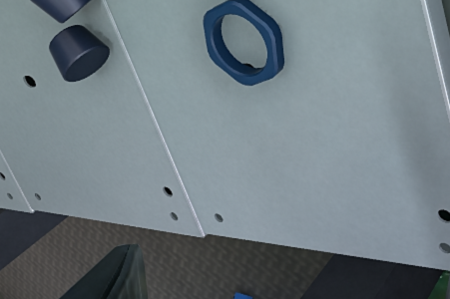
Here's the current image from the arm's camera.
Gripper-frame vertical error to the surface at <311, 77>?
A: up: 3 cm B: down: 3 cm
B
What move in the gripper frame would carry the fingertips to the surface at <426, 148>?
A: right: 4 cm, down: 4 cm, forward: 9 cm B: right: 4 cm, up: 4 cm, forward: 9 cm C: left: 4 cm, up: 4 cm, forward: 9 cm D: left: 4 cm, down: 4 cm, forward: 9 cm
A
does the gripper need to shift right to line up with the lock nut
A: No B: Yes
A
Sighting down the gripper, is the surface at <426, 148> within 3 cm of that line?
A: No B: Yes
A
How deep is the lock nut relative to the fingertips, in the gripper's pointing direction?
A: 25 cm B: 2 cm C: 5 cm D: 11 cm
D
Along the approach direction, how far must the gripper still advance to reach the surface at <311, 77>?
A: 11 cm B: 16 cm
A
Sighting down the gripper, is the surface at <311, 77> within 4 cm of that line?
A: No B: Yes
B
